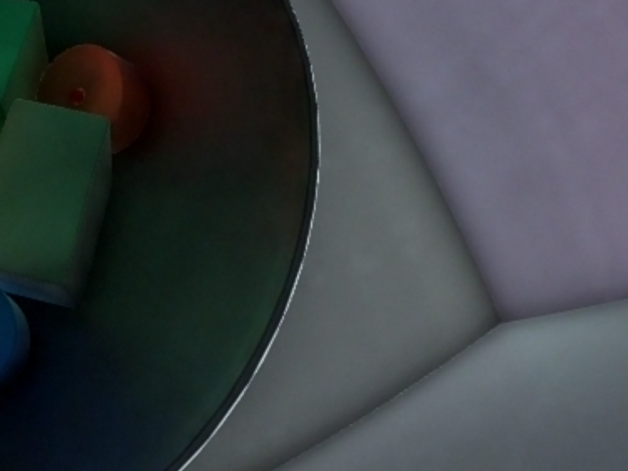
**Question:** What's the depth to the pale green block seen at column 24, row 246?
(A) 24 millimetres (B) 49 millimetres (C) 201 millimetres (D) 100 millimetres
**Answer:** D

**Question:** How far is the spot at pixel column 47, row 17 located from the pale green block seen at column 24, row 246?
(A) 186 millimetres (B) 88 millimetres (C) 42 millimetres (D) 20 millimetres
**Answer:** B

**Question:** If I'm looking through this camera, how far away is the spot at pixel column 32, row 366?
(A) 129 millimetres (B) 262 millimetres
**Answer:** A

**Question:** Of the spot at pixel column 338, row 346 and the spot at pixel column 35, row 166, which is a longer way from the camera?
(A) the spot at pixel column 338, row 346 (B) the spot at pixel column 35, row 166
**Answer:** A

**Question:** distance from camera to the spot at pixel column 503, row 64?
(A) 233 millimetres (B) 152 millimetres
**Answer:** B

